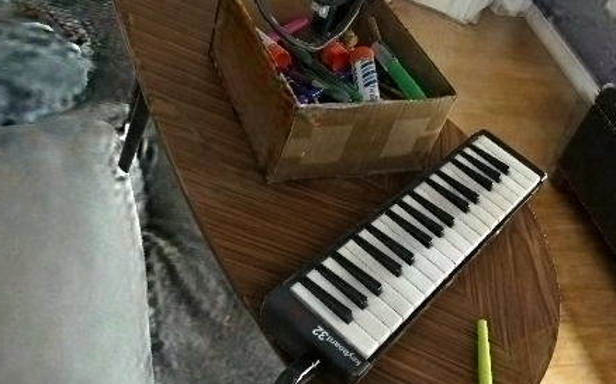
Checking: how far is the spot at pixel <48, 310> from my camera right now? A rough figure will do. roughly 36 inches
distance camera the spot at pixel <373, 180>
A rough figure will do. roughly 31 inches
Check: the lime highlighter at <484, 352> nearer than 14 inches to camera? nope
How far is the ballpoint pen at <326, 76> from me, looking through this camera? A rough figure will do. roughly 30 inches
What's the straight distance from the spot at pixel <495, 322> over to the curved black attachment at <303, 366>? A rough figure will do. roughly 9 inches
